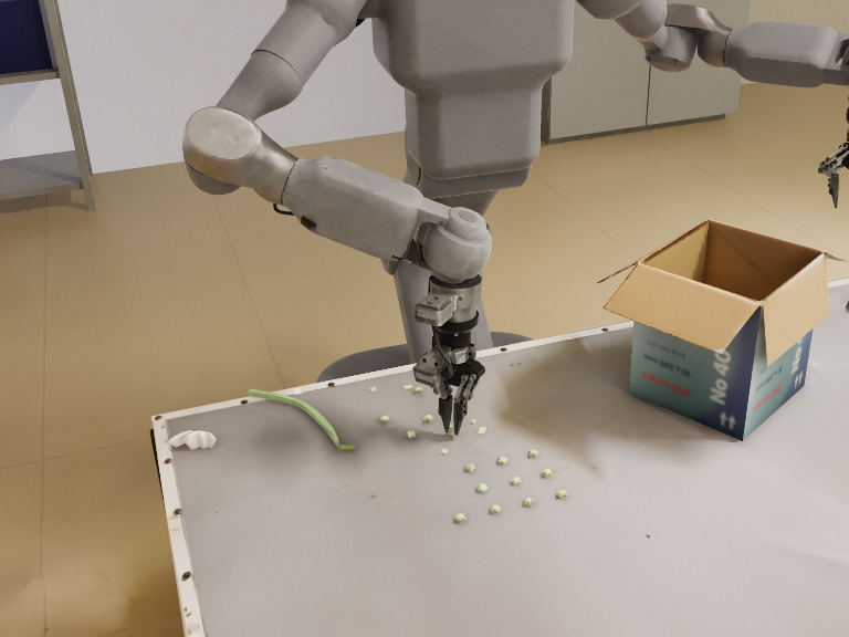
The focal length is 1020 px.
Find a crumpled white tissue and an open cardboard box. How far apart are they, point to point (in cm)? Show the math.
Crumpled white tissue: pixel (198, 437), depth ≈ 154.9 cm
Open cardboard box: pixel (744, 293), depth ≈ 165.6 cm
Offset across the image ≈ 89.2 cm
Depth offset = 165.6 - 154.9 = 10.7 cm
Distance = √(offset across the image² + depth offset²) = √(89.2² + 10.7²) = 89.8 cm
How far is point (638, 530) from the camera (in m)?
1.359
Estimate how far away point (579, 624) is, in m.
1.217
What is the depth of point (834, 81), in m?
1.774
